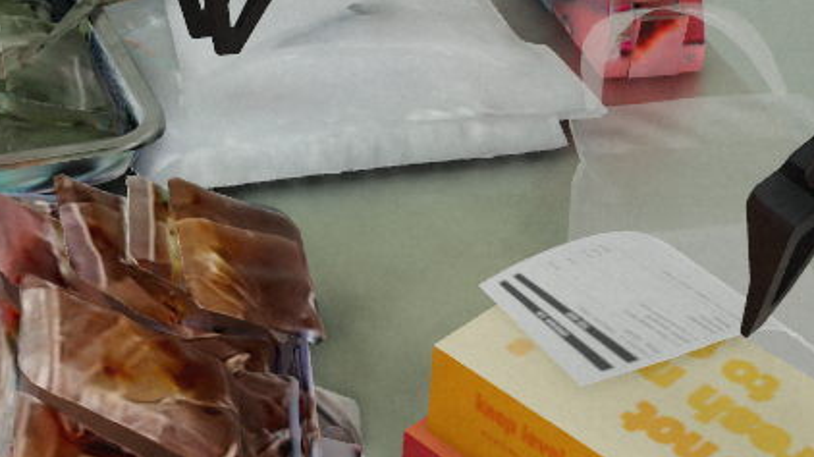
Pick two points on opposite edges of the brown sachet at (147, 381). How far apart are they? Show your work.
Real span ≈ 11.6 cm
Endpoints: (19, 317), (240, 429)
Apparent span = √((240 - 19)² + (429 - 317)²) = 248 px
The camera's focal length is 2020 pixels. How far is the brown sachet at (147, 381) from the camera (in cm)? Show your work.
Distance = focal length × real span / apparent span = 2020 × 11.6 / 248 = 94.5 cm
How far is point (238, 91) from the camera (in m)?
1.159
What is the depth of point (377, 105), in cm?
116.3
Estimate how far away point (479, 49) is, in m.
1.218
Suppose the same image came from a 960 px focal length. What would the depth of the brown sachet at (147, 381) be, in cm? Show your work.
Distance = focal length × real span / apparent span = 960 × 11.6 / 248 = 44.9 cm
